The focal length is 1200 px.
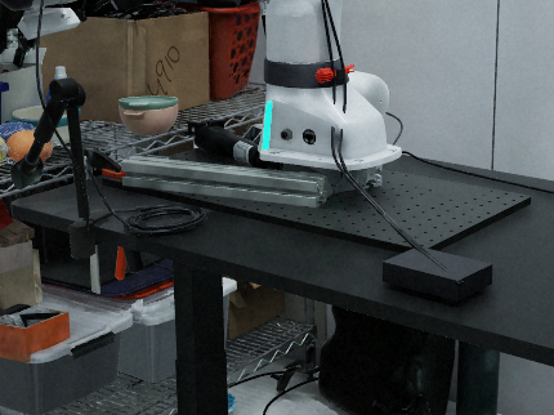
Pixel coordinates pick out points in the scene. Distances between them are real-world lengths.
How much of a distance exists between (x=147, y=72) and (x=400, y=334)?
0.795 m

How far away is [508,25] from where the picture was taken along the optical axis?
256.6cm

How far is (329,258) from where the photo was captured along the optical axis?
5.142 ft

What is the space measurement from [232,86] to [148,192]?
920mm

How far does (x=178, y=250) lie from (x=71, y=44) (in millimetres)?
1089

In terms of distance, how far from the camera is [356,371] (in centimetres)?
276.9

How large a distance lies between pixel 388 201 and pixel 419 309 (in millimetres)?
401

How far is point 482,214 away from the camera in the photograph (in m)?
1.701

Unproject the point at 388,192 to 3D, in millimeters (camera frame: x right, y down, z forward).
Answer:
(169, -22, 1815)

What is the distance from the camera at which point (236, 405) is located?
2.891 m

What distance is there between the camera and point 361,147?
5.677 ft

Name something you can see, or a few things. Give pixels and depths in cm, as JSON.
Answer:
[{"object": "navy lid", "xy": [124, 288], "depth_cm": 262.6}]

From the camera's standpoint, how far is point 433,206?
5.712 feet

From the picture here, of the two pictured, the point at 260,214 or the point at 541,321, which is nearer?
the point at 541,321

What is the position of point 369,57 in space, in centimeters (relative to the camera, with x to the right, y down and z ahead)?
(21.4, -34.8, 278.5)

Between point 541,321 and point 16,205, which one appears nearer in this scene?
point 541,321

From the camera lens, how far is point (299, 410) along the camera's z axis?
2857 mm
